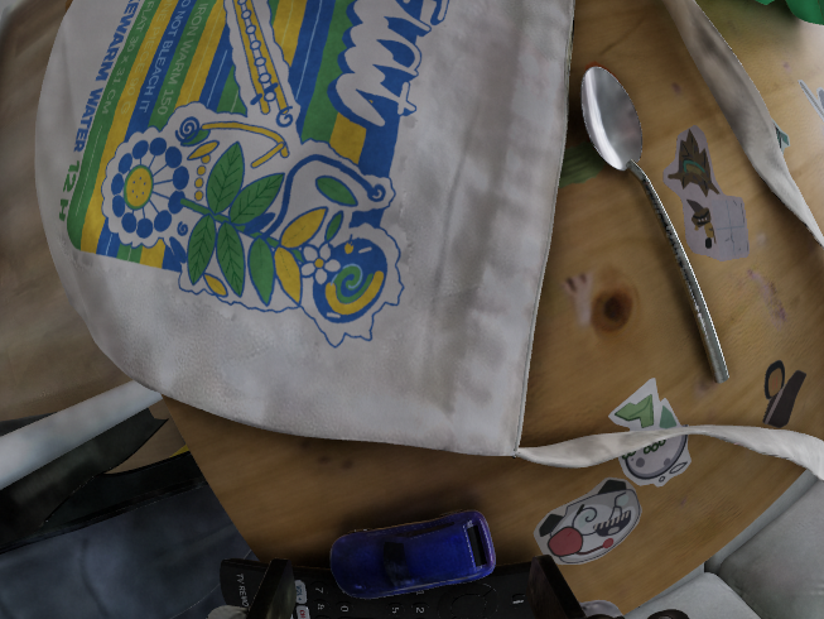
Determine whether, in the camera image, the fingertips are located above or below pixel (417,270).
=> Below
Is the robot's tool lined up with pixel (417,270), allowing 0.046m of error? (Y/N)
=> N
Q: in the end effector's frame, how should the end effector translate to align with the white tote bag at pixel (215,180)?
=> Left: 0.083m / up: 0.148m
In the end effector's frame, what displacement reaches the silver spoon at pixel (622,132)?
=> Right: 0.098m / up: 0.173m / forward: 0.033m
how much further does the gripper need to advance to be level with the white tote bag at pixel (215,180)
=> 0.030m
